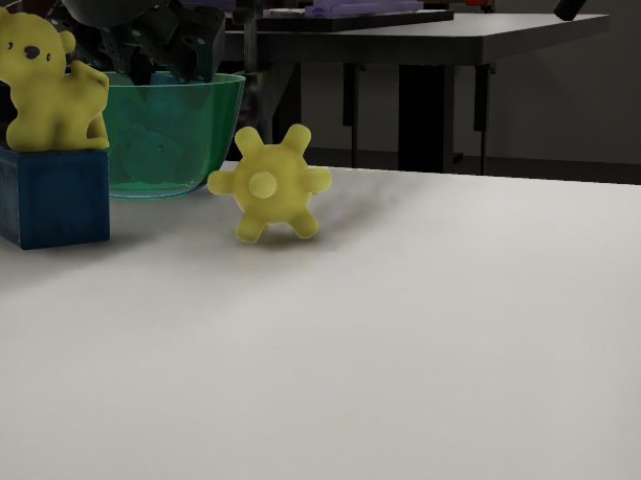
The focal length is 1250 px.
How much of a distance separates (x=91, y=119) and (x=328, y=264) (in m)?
0.181

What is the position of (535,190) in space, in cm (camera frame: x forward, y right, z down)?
(94.9, 16.4, -3.7)

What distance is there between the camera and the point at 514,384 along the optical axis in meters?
0.485

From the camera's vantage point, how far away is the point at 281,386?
48.2 centimetres

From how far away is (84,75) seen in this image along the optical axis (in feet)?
2.478

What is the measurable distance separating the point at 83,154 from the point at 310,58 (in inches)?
16.78

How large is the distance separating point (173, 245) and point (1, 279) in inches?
4.75

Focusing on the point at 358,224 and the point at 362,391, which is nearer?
the point at 362,391

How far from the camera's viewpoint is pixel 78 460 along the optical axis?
405mm

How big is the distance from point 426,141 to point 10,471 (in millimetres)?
1519

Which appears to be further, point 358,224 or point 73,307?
point 358,224

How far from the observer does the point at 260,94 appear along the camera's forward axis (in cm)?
112.8

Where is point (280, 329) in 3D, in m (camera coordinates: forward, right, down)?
(0.561, -0.018, 0.040)

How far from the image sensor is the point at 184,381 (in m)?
0.488

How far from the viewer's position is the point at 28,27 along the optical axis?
0.724 metres

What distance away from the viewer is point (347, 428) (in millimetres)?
436

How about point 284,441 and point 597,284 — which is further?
point 597,284
